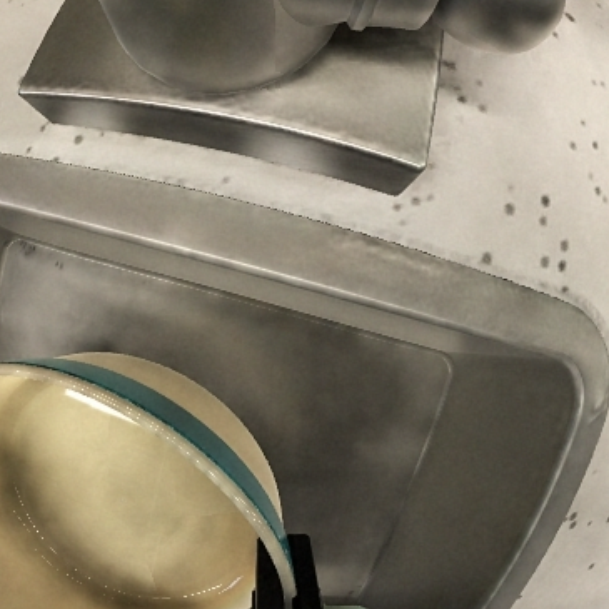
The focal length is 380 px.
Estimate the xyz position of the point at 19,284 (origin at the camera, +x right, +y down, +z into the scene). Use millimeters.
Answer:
(-128, -8, 139)

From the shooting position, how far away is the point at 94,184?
0.076 meters

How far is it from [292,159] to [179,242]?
0.097 feet

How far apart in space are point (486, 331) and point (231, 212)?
6.2 cm

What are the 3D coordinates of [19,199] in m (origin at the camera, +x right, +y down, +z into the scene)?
(-0.070, -0.026, 0.074)

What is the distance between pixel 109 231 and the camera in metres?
0.076

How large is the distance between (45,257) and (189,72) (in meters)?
0.131

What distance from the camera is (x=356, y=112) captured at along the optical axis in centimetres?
6.4

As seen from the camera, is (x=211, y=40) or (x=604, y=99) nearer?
(x=211, y=40)

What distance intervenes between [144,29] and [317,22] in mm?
26

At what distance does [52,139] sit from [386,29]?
0.084m

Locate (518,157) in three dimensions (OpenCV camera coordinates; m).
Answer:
(0.056, -0.037, 0.084)

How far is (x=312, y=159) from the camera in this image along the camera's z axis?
0.241 feet

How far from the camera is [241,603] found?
0.113 m

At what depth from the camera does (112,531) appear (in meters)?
0.120

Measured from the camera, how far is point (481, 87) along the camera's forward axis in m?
0.083

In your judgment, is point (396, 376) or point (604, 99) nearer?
point (604, 99)

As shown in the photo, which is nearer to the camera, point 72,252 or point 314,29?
point 314,29

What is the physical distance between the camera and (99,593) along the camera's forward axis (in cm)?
11.7

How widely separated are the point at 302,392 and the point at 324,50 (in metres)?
0.120

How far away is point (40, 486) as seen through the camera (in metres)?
0.117

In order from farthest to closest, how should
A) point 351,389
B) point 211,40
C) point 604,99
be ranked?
point 351,389
point 604,99
point 211,40

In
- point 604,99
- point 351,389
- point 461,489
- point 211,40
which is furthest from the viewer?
point 351,389
